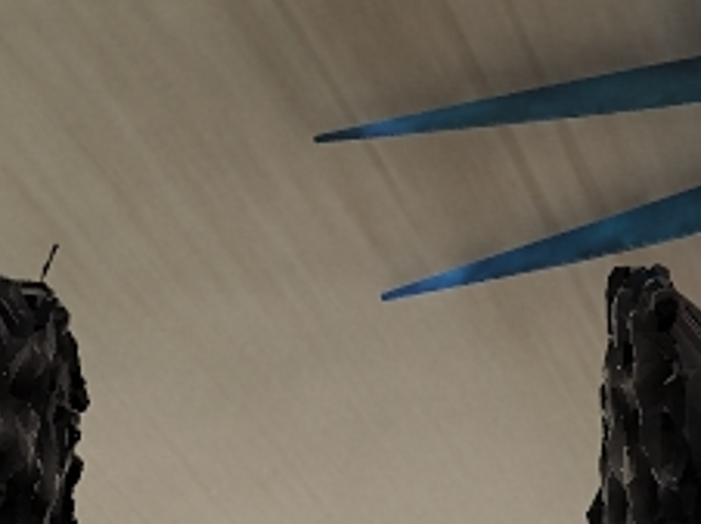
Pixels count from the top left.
The spot at pixel (10, 339) has a depth from the camera of 79 millimetres.
Looking through the camera, the spot at pixel (606, 75) is about 134 millimetres away.
In the real scene, the spot at pixel (389, 293) and the spot at pixel (10, 339) are separated by 79 millimetres, point to point.
The nearer to the camera, of the spot at pixel (48, 410) and the spot at pixel (389, 293), is the spot at pixel (48, 410).
The z-distance from the camera to the spot at pixel (631, 358) is 85 millimetres.
The distance from the camera to the spot at pixel (625, 451) comes out to 85 millimetres.
